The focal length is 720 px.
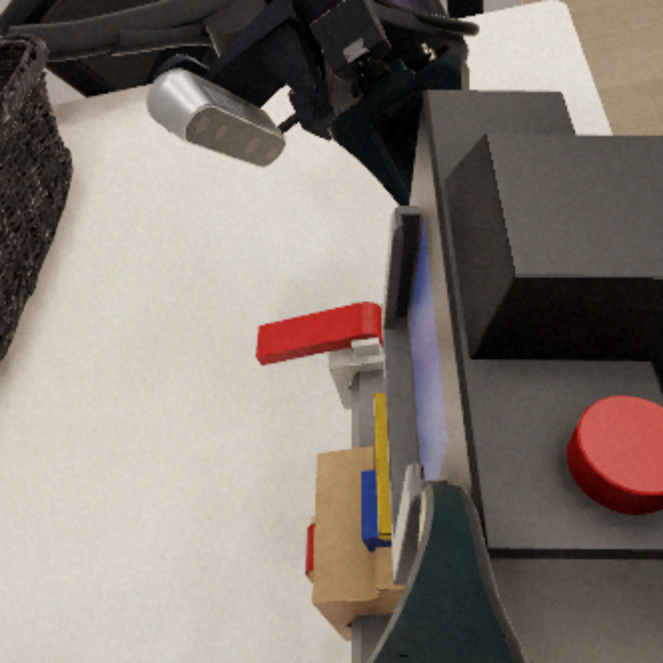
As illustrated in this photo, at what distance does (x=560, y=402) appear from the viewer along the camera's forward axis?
0.361 feet

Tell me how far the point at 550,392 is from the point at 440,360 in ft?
0.086

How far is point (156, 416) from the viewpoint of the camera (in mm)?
420

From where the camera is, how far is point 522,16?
59.4cm

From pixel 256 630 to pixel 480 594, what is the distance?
27.8cm

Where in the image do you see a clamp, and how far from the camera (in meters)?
[354, 352], 0.263 meters

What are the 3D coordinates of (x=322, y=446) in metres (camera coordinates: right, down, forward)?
(-0.005, 0.062, 0.381)

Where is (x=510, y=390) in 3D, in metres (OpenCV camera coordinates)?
(0.028, 0.009, 0.111)

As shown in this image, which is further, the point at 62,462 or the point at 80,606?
the point at 62,462

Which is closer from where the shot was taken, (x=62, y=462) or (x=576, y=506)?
(x=576, y=506)

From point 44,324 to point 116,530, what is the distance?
7.05 inches

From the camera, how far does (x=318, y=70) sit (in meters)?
0.305

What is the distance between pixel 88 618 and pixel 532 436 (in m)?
0.312

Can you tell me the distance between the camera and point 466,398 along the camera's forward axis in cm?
11.1

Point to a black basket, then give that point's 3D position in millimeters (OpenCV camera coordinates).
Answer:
[20, 144], at (-216, -128, 507)

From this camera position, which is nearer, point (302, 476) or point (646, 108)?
point (302, 476)

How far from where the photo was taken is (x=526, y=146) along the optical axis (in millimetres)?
129

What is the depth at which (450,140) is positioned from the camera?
6.05 inches

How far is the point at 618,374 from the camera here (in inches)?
4.47
